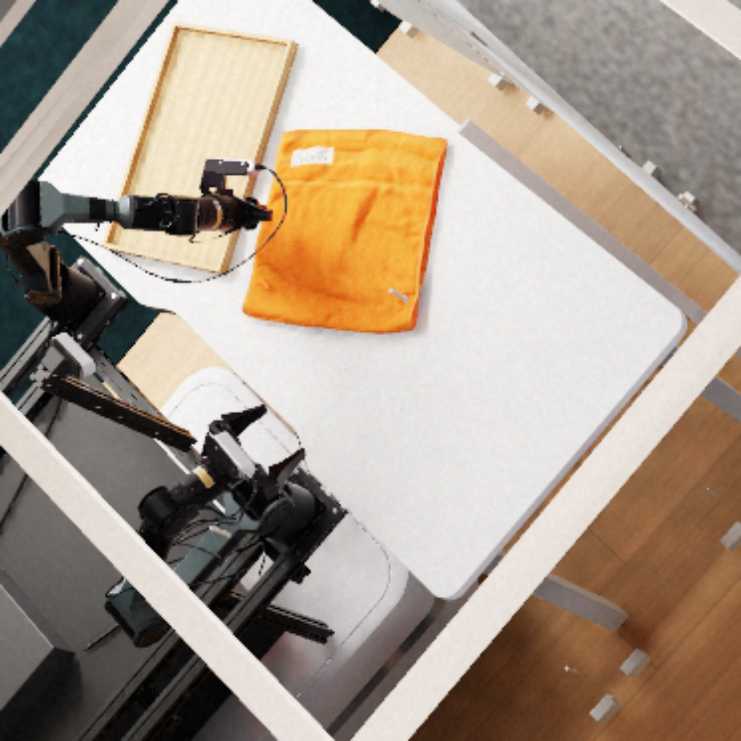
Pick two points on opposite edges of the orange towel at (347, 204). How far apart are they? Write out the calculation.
Real size ≈ 35.5 cm
Endpoints: (327, 328), (360, 129)
Apparent size = √((360 − 327)² + (328 − 129)²) = 202 px
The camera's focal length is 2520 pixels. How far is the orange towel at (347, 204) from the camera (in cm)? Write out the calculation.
Depth = focal length × real size / apparent size = 2520 × 35.5 / 202 = 442.9 cm
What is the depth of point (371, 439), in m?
4.190
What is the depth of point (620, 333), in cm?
401.4
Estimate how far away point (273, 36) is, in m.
4.431
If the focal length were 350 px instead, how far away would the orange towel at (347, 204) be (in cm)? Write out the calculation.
Depth = focal length × real size / apparent size = 350 × 35.5 / 202 = 61.5 cm
